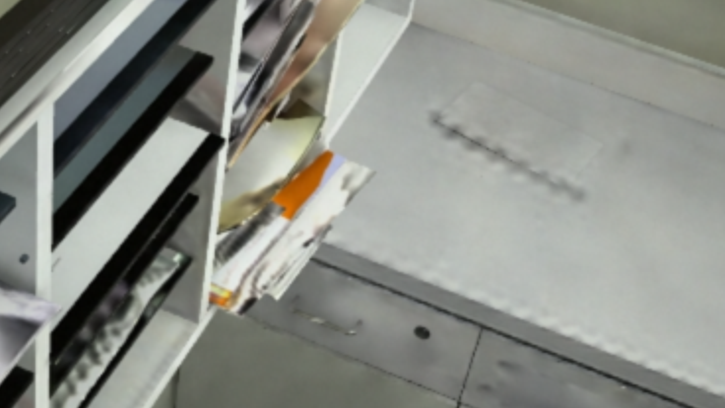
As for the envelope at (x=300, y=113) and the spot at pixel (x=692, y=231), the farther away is the spot at pixel (x=692, y=231).
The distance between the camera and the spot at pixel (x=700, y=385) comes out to 1.87 m.
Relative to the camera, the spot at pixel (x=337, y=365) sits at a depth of 2.09 m.
